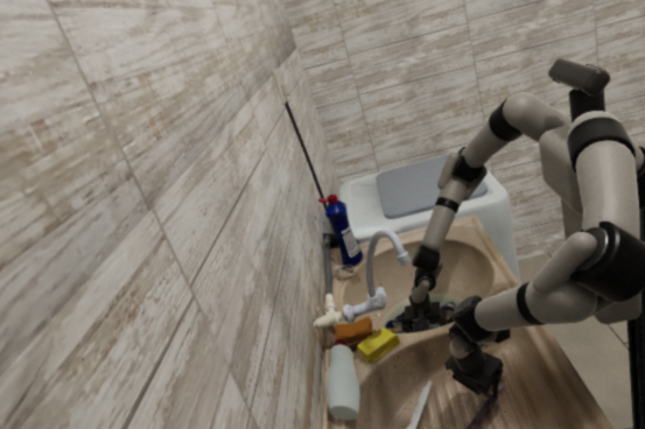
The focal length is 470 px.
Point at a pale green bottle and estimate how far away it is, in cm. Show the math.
Location: (336, 392)
Opposite edges: (326, 379), (357, 379)
Span in the image = 357 - 326 = 31 px
True span ~ 6.9 cm
Depth = focal length * true span / span in the image = 470 * 6.9 / 31 = 104.6 cm
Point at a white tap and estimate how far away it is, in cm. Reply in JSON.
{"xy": [348, 315], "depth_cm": 109.4}
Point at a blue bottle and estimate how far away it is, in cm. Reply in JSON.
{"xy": [343, 237], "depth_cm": 148.0}
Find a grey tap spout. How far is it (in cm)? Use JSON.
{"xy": [404, 259], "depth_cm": 92.4}
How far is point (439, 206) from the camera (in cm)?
128.4
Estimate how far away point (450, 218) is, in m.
1.27
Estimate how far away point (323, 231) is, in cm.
165.3
